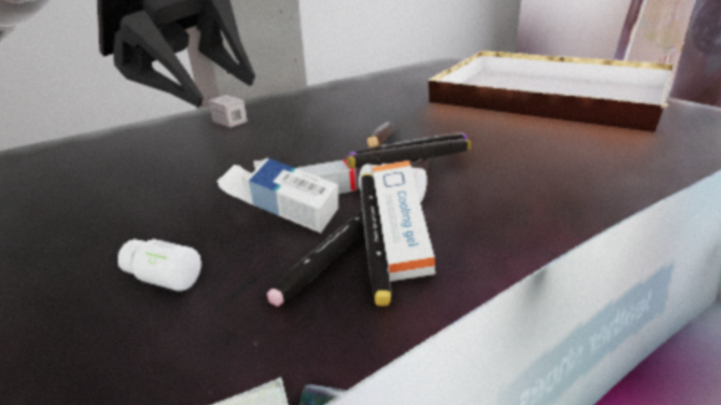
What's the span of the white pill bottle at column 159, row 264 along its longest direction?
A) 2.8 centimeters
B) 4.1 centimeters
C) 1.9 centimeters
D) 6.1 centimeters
D)
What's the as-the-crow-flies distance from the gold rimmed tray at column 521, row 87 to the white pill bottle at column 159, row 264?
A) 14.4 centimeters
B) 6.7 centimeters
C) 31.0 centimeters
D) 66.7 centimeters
D)
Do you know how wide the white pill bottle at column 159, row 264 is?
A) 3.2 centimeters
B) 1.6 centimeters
A)
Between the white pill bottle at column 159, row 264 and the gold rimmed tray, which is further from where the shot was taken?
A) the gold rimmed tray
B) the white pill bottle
A)
